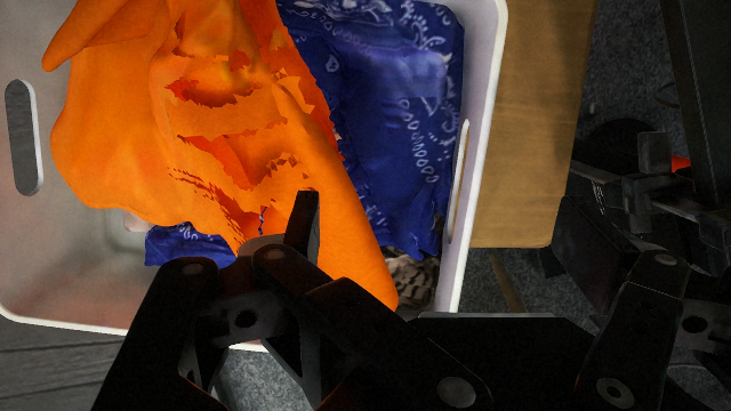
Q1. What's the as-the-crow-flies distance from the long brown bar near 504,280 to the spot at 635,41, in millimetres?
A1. 640 millimetres

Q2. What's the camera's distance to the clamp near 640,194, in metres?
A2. 0.381 metres

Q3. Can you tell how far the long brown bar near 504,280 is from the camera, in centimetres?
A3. 110.2 centimetres

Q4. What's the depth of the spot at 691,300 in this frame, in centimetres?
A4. 11.4 centimetres

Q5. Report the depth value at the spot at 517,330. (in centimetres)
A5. 9.7 centimetres

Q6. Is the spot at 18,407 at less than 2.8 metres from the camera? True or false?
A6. true

